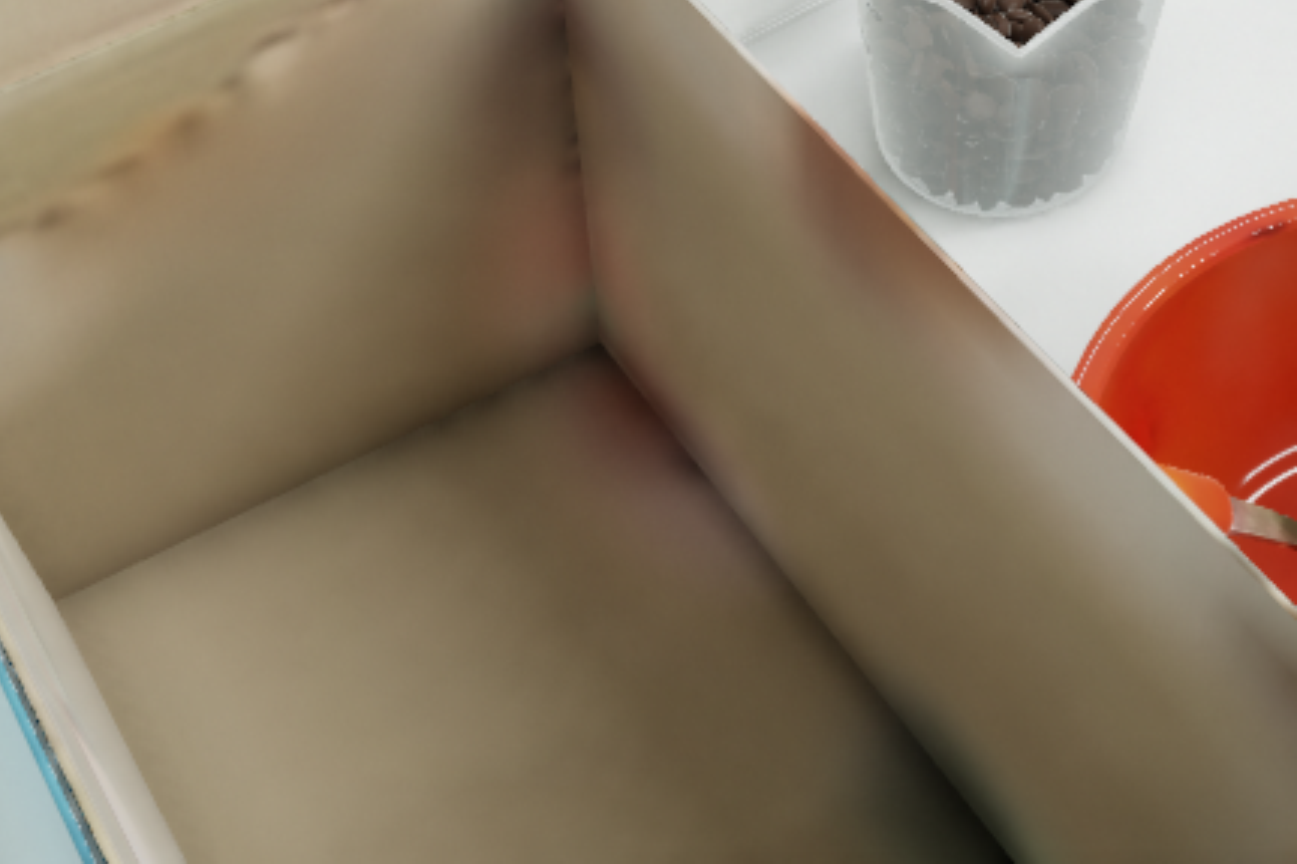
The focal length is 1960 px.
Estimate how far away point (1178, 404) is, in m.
0.447
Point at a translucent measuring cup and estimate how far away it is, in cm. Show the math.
Pixel: (1009, 115)
Edge pixels: (867, 58), (1149, 58)
Apparent size = 1149 - 867 = 282 px
Actual size ≈ 6.8 cm
Depth = focal length * actual size / apparent size = 1960 * 6.8 / 282 = 47.3 cm
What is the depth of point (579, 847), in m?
0.418
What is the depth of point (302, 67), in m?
0.379
